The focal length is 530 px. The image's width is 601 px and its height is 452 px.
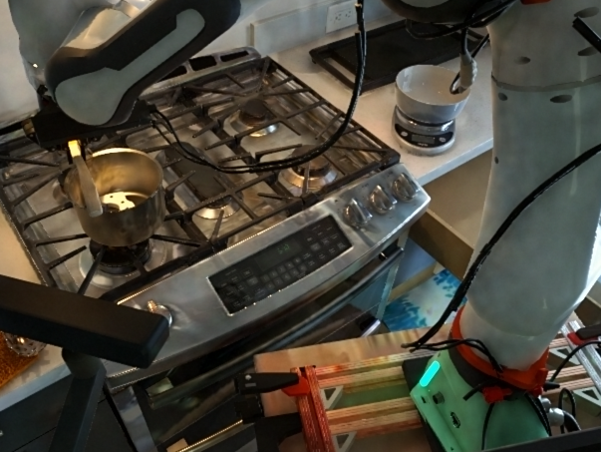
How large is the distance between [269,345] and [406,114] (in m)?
0.65

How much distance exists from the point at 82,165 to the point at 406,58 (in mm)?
1058

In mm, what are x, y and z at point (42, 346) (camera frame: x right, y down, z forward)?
(-421, 197, 841)

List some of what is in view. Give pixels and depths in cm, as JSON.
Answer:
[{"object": "bowl", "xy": [429, 94], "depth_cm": 138.5}]

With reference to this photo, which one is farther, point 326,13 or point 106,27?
point 326,13

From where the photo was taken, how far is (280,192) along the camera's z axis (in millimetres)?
1140

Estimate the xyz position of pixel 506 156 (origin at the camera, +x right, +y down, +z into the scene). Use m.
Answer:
(0.194, -0.065, 0.510)

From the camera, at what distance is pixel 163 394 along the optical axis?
969 mm

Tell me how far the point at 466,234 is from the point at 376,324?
13.73 inches

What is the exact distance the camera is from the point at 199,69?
1.39 m

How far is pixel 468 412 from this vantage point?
0.71 meters

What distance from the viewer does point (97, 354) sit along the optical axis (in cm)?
43.8

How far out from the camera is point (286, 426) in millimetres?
801

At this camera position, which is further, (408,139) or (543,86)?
(408,139)

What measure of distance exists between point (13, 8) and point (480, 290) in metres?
0.60

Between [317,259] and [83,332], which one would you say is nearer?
[83,332]

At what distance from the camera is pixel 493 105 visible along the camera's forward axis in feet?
1.67

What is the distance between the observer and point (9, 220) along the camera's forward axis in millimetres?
1063
